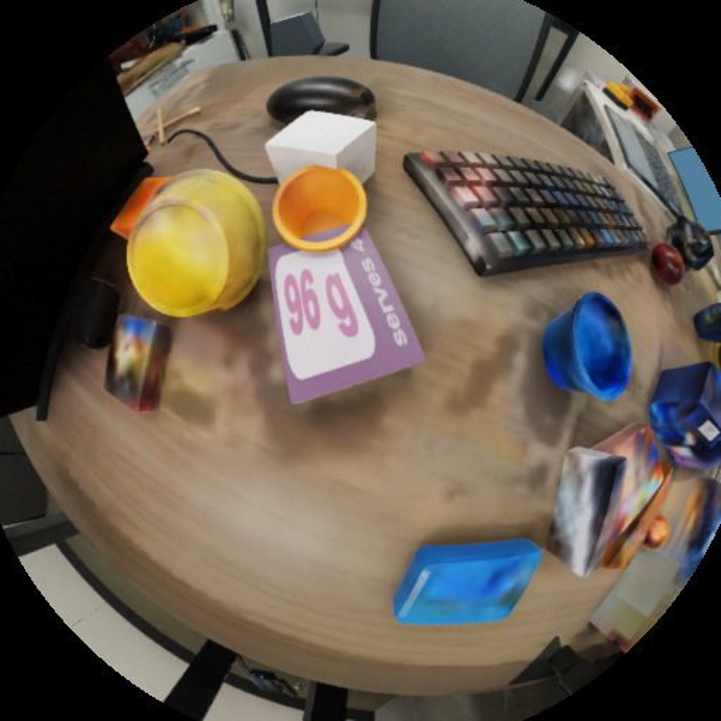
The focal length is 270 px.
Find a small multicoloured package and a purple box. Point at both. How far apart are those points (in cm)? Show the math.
Small multicoloured package: pixel (148, 347), depth ≈ 15.6 cm
Purple box: pixel (341, 338), depth ≈ 13.8 cm
Gap across the image ≈ 14.5 cm
Depth gap = 15.6 - 13.8 = 1.8 cm
Distance = √(gap across the image² + depth gap²) = √(14.5² + 1.8²) = 14.6 cm
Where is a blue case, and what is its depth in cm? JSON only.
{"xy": [462, 590], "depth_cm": 12.5}
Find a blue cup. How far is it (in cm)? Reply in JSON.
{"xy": [587, 338], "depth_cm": 16.7}
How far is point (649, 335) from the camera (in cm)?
17.3
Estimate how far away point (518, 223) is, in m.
0.159
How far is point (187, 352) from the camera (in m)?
0.176
